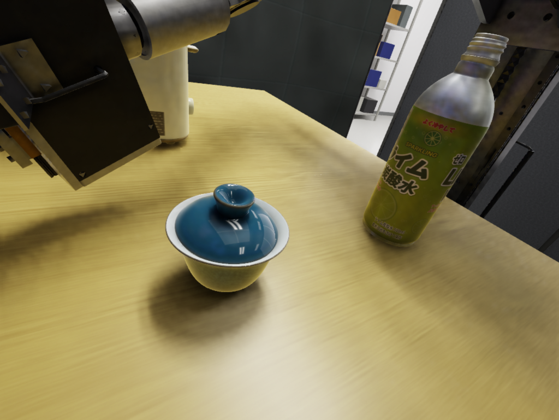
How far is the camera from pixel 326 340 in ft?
0.586

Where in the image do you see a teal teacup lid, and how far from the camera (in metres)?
[218,237], 0.160 metres

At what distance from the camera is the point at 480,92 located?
0.209 m

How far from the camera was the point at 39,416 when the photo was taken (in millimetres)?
119

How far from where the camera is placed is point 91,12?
0.155 meters

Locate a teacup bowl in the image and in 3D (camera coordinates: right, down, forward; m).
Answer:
(209, 270), at (-0.043, 0.038, 0.163)

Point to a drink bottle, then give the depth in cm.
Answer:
[444, 122], 21.8 cm

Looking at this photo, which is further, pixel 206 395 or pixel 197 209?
pixel 197 209

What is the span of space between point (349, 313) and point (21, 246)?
0.249m

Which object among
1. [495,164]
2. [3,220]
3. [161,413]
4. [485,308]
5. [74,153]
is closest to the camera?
[161,413]

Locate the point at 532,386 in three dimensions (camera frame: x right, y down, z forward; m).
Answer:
(0.175, 0.122, 0.181)

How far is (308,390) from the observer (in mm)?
151

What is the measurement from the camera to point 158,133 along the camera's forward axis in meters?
0.227

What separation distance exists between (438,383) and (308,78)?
5.173 feet

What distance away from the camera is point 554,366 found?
198 mm

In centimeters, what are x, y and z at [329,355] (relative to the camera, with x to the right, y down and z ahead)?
(3.3, 9.5, 17.0)

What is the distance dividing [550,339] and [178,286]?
0.306 m

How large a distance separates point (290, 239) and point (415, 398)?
0.494ft

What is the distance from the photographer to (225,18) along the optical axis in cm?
22.6

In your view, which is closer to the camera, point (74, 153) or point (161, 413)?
point (161, 413)
